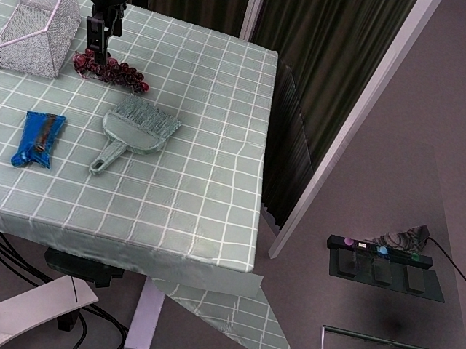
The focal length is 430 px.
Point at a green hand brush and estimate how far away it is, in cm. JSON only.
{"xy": [139, 139], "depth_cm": 78.9}
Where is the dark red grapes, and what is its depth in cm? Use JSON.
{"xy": [130, 78], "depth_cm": 85.3}
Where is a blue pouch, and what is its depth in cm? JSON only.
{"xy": [41, 140], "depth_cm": 71.7}
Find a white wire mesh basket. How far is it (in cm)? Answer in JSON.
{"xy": [15, 41], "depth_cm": 77.2}
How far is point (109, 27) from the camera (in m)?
0.740
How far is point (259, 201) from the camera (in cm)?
79.9
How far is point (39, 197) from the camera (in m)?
0.681
